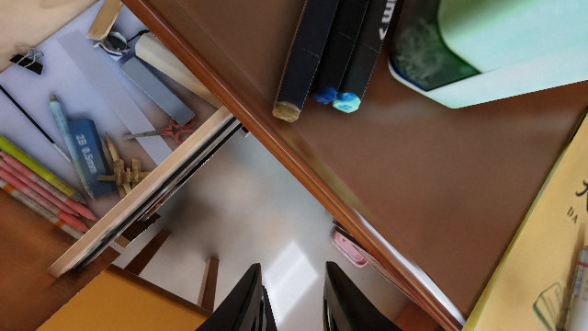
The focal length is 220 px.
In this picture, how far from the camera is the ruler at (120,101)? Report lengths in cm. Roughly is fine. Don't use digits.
Thirty-one centimetres.
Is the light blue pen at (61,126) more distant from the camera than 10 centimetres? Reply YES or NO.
YES.
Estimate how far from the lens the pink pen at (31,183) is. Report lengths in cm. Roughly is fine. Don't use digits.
Twenty-eight centimetres.
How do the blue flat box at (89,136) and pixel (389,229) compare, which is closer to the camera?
Pixel (389,229).
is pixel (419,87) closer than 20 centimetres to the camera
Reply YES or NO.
YES.
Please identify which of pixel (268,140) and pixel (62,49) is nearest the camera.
Pixel (268,140).
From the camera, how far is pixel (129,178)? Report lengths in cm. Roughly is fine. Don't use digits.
Thirty centimetres.
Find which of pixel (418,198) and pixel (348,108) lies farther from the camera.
Pixel (418,198).
